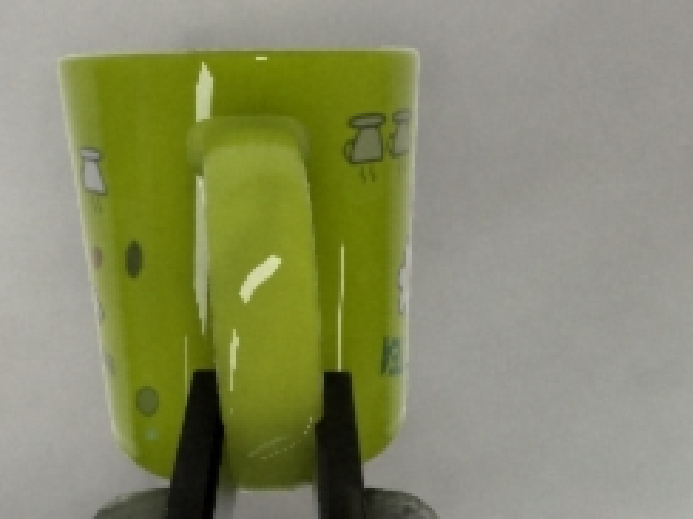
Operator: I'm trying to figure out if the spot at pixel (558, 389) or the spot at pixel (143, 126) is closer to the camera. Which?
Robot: spot at pixel (143, 126)
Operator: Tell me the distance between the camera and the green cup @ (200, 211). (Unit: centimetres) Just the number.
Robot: 12.7
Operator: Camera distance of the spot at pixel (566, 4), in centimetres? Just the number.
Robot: 22.4
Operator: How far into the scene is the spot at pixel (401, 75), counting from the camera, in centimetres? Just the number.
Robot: 14.2
